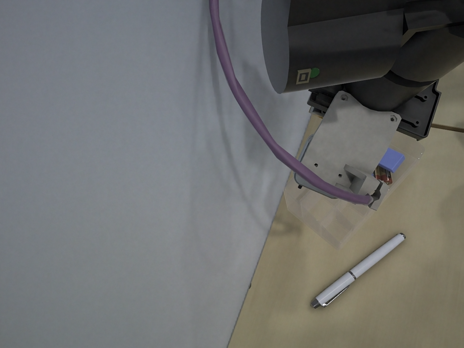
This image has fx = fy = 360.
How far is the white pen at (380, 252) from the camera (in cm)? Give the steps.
Real span ~ 7.9 cm
Edges: (353, 274), (404, 234)
Apparent span = sqrt((404 - 353)**2 + (274 - 234)**2) = 65 px
Depth = focal length * real span / apparent span = 360 * 7.9 / 65 = 43.8 cm
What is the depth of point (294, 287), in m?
0.445
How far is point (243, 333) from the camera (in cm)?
43.4
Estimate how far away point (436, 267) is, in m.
0.421
